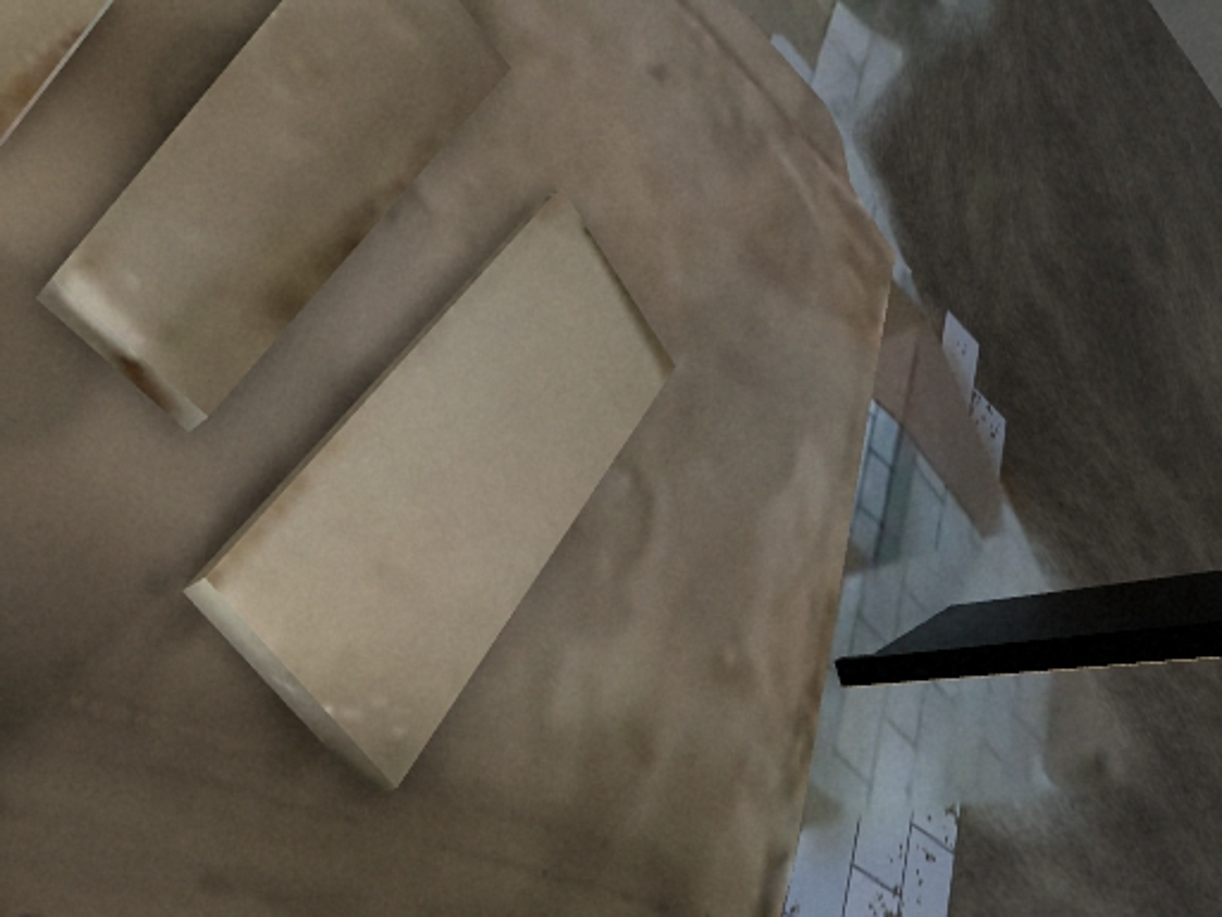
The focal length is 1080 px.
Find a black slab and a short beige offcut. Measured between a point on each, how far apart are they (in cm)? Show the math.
Black slab: pixel (984, 638), depth ≈ 170.3 cm
Short beige offcut: pixel (356, 595), depth ≈ 29.4 cm
Offset in the image plane ≈ 70.5 cm
Depth offset = 170.3 - 29.4 = 140.9 cm
Total distance = sqrt(offset in the image plane^2 + depth offset^2) = sqrt(70.5^2 + 140.9^2) = 157.6 cm
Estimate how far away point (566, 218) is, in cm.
38.6
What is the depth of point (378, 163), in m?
0.338
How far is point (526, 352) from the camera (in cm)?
35.7
